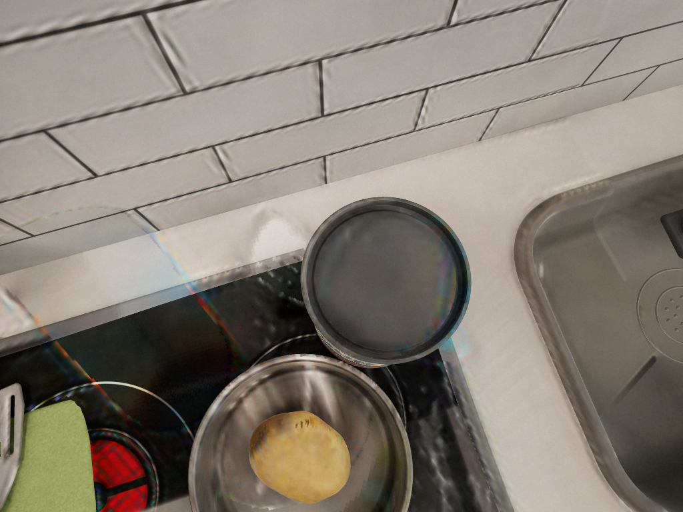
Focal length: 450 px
> Range to the soup can @ (382, 307) in mm? Tell me briefly.
Around 170mm.
> which is nearer, the yellow potato @ (285, 450) or the point at (451, 233)
Tell me briefly.
the point at (451, 233)
> Taking 430mm as the threshold, is the point at (232, 216) beyond it from the camera? (yes/no)
No
